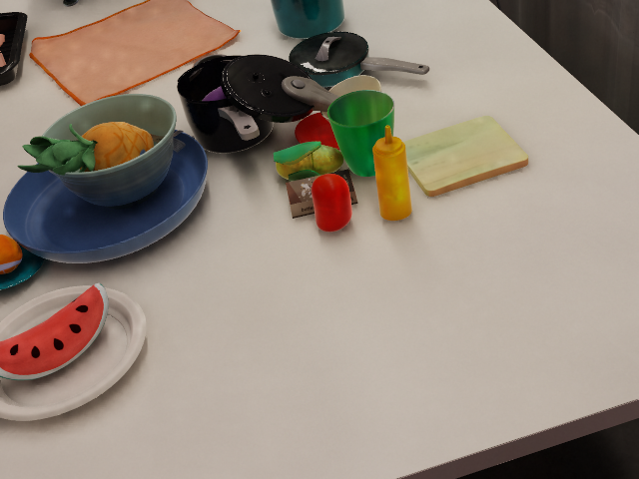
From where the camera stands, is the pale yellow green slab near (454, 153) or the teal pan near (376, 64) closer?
The pale yellow green slab is nearer the lens.
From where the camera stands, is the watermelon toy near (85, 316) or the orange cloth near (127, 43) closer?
The watermelon toy is nearer the lens.
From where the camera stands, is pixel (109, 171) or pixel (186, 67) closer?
Pixel (109, 171) is nearer the lens.
